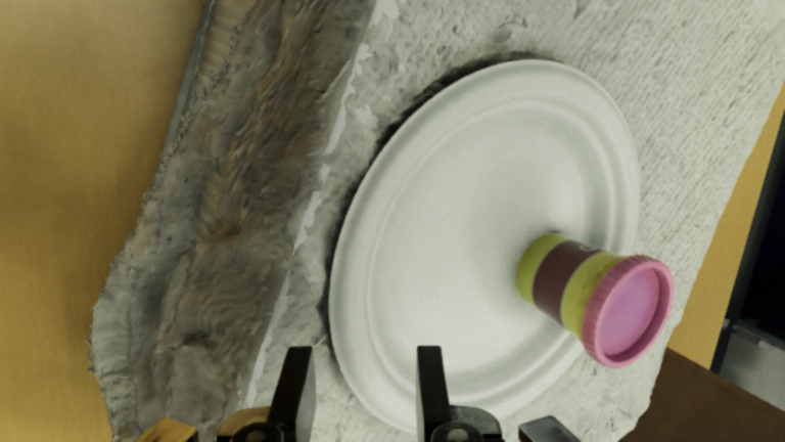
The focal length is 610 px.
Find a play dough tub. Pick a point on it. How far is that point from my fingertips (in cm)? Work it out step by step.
Where the fingertips would meet: pixel (366, 375), depth ≈ 18.3 cm
Play dough tub: pixel (579, 265), depth ≈ 26.7 cm
Forward = object depth − fingertip depth = 26.7 − 18.3 = 8.4 cm
Right of the fingertips ≈ 9.0 cm
Down from the fingertips ≈ -2.7 cm
Distance = √(forward² + right² + down²) = √(8.4² + 9.0² + (-2.7)²) = 12.6 cm
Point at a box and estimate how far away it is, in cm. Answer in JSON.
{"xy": [237, 402], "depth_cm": 23.3}
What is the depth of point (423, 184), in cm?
24.9
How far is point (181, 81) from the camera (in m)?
0.336
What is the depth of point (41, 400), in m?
0.353
